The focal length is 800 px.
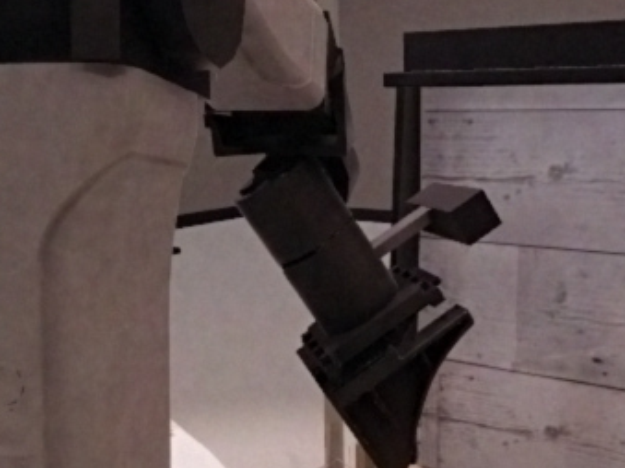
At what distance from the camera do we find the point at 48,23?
210 mm

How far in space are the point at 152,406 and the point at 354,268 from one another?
0.263m

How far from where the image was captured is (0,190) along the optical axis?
0.670 feet

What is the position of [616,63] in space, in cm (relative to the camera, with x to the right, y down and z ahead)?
(21.9, -12.2, 56.0)

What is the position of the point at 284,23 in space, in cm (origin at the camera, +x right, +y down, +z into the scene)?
(-1.2, -9.8, 38.3)

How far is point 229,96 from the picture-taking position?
0.421 m

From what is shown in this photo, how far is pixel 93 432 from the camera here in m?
0.205

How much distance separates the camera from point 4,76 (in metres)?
0.203

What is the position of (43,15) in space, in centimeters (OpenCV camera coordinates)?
(-6.5, -5.3, 20.8)

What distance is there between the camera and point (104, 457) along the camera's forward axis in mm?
207

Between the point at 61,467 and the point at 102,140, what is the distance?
3.21 inches

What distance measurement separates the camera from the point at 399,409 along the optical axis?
1.622ft

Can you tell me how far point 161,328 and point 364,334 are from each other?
0.255 metres

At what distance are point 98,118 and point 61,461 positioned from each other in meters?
0.085

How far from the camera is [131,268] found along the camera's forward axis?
0.219 metres

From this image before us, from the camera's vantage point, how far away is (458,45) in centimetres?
63.3
